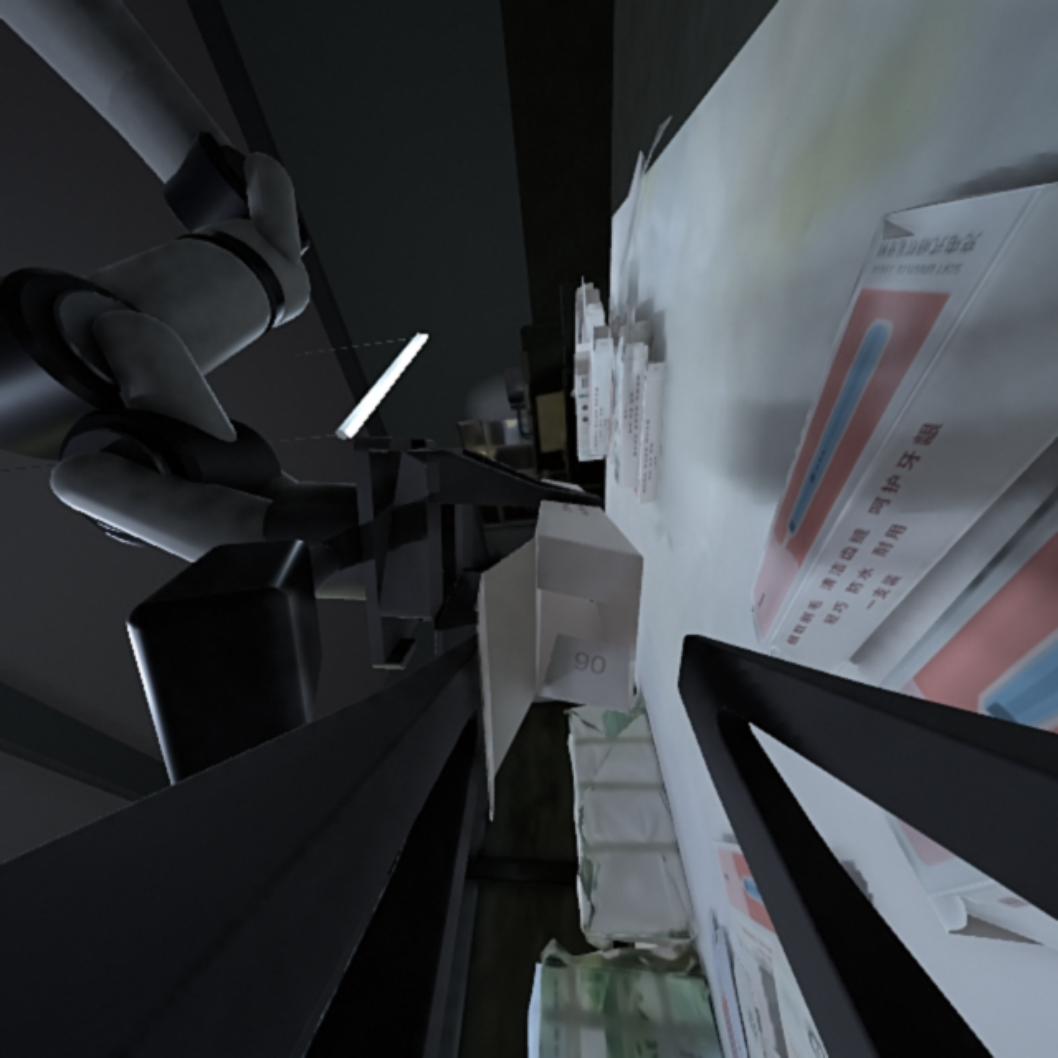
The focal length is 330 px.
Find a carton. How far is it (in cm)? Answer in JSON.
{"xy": [724, 977], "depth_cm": 32.3}
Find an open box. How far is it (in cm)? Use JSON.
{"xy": [569, 571], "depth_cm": 9.0}
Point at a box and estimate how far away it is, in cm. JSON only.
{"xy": [653, 424], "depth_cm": 44.3}
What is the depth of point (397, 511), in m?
0.13
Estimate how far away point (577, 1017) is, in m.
0.40
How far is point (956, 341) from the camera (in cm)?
8.3
